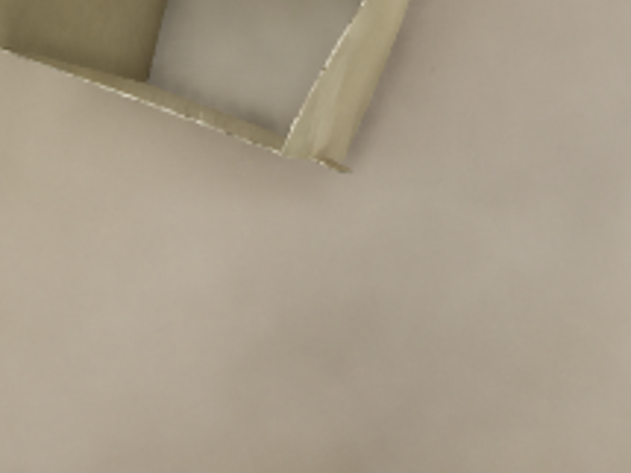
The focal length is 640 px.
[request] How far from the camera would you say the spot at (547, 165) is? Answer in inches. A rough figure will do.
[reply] 10 inches
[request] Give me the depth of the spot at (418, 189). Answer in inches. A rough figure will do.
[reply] 10 inches
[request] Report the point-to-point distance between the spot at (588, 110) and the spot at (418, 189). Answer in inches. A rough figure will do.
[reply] 3 inches
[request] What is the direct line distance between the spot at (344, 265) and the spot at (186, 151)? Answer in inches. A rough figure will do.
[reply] 3 inches
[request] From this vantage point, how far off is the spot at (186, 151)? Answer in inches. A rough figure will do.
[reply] 11 inches
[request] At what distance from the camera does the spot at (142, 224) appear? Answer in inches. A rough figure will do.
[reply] 11 inches
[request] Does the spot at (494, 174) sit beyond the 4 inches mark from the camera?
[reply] yes
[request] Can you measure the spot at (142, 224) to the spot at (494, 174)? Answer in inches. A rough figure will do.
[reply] 6 inches
